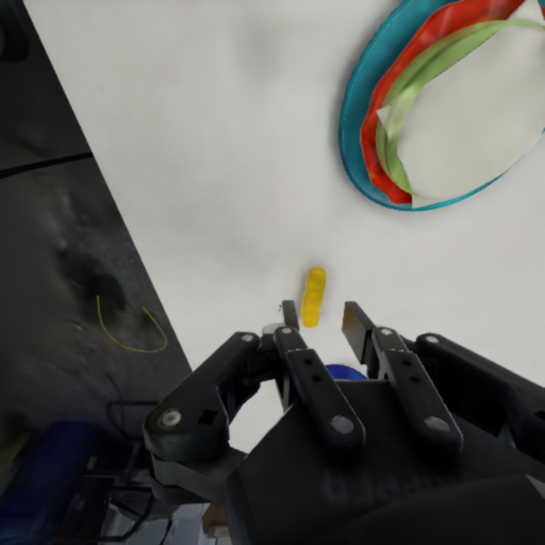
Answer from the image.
How far is it from the toy burger cheese at pixel (489,131) over to the toy burger lettuce at pixel (410,78)?
A. 3.0 cm
B. 4.3 cm
C. 6.1 cm
=> B.
How far is it from the yellow fry at pixel (315,303) over to the spot at pixel (534,139)?
A. 6.4 cm
B. 30.4 cm
C. 14.0 cm
=> C.
How far is it from the spot at pixel (262,295) over to the spot at pixel (274,357)?
A. 9.0 cm
B. 4.1 cm
C. 19.5 cm
=> A.
How far is it from the spot at pixel (178,144) over to the spot at pixel (54,269)?
A. 128.7 cm
B. 60.4 cm
=> A.
How far is it from the spot at pixel (312,9) over to the spot at pixel (23,182)?
A. 116.4 cm
B. 482.0 cm
C. 236.8 cm
D. 981.0 cm
=> A.
What's the z-distance of the spot at pixel (274,357) from the camera?
A. 76.5 cm
B. 41.0 cm
C. 11.8 cm
D. 22.0 cm
=> C.
Can you tell how far the spot at pixel (178,144) is from the camera?
A. 7.1 cm
B. 27.9 cm
C. 14.0 cm
=> C.
